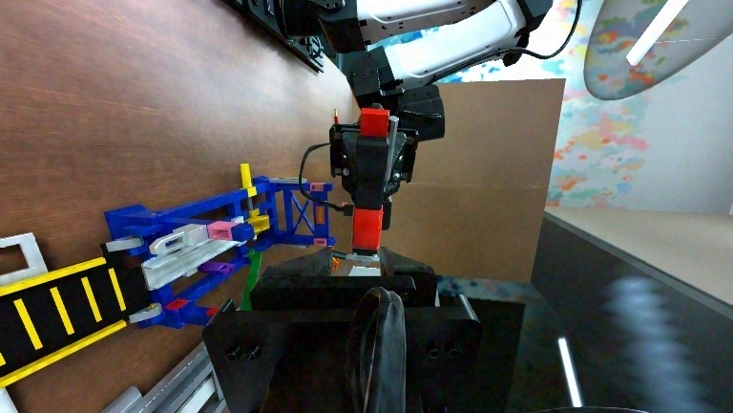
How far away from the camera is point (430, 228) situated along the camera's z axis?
1.022m

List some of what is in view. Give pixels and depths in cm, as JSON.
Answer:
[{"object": "ramp", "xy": [44, 300], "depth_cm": 16.8}]

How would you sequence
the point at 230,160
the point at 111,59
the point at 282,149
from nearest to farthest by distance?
the point at 111,59, the point at 230,160, the point at 282,149

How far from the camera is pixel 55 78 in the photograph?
178 mm

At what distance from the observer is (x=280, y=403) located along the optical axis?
0.068 meters

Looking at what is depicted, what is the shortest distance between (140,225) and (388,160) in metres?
0.224

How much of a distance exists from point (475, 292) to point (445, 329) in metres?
1.092

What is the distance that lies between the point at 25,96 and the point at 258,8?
29.2 cm

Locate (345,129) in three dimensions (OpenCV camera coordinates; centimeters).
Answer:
(-2.2, -8.3, 25.6)

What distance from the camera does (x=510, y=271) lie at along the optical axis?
3.318ft

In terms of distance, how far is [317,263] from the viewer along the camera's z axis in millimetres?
136

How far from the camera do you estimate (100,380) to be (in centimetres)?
21.4

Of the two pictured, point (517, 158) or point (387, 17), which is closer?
point (387, 17)

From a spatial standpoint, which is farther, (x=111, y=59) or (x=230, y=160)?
(x=230, y=160)

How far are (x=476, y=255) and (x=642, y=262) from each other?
1.063 metres

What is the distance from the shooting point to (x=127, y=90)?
222 mm

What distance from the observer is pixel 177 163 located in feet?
0.893

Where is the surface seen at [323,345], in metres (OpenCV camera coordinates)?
(-0.015, 0.047, 0.081)
